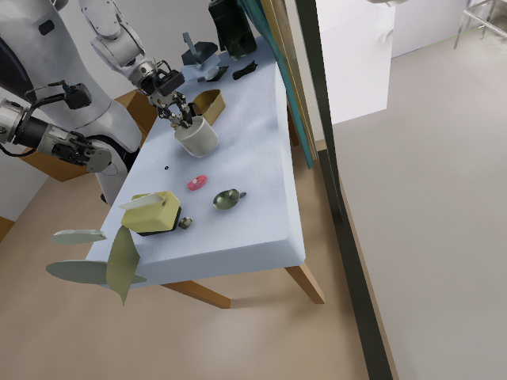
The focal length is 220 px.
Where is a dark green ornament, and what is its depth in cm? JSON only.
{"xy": [234, 195], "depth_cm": 49.1}
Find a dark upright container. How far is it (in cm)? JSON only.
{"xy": [230, 24], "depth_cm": 96.7}
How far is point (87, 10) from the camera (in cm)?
51.9
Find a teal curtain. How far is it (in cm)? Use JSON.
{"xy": [256, 18], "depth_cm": 78.9}
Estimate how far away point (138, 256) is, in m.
0.540
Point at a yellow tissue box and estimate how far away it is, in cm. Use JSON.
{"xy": [146, 215], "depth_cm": 49.5}
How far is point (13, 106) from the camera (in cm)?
37.7
